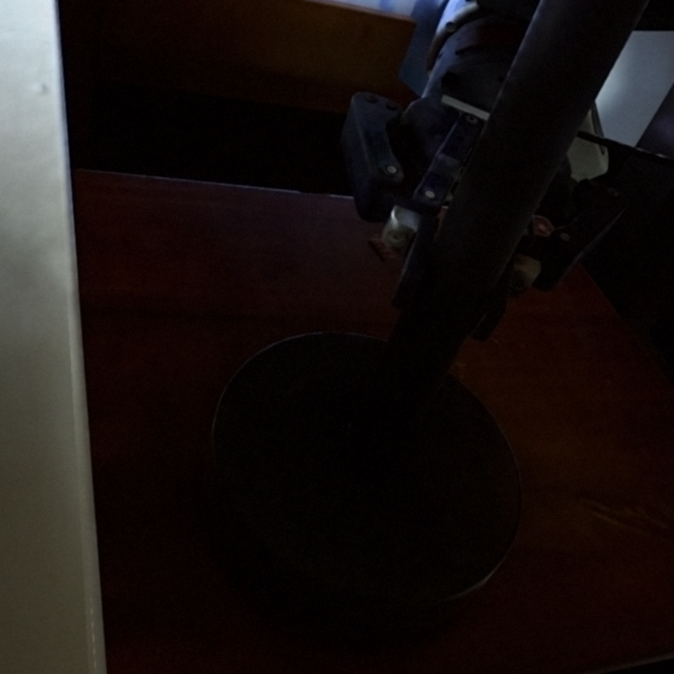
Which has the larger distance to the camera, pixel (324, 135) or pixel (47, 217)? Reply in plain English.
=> Of pixel (324, 135) and pixel (47, 217), the camera is farther from pixel (324, 135).
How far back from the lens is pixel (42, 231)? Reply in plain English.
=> From where the picture was taken, pixel (42, 231) is about 18.3 cm away.
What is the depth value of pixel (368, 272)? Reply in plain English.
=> The estimated depth of pixel (368, 272) from the camera is 51.2 cm.
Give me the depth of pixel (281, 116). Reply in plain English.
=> Looking through the camera, pixel (281, 116) is about 168.8 cm away.
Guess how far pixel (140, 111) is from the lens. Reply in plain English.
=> As far as I can tell, pixel (140, 111) is 151.9 cm from the camera.
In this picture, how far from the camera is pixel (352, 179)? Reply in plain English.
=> Measured from the camera, pixel (352, 179) is 31.6 cm away.
